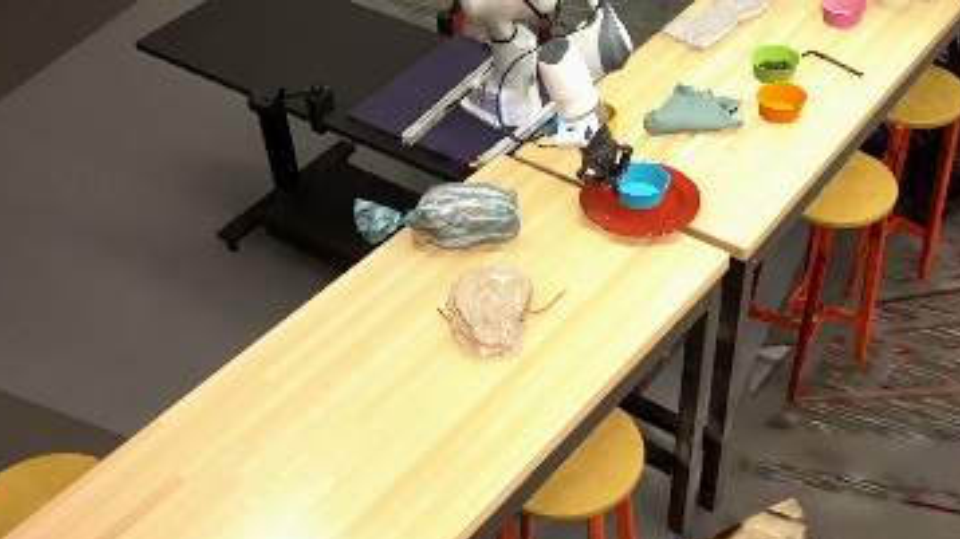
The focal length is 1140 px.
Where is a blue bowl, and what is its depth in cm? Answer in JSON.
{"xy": [639, 183], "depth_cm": 245.7}
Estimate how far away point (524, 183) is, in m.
2.512
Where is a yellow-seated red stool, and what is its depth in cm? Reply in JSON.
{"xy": [937, 111], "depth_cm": 321.8}
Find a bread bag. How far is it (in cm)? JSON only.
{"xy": [492, 207], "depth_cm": 230.2}
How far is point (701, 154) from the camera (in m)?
2.579
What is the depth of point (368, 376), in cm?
211.2
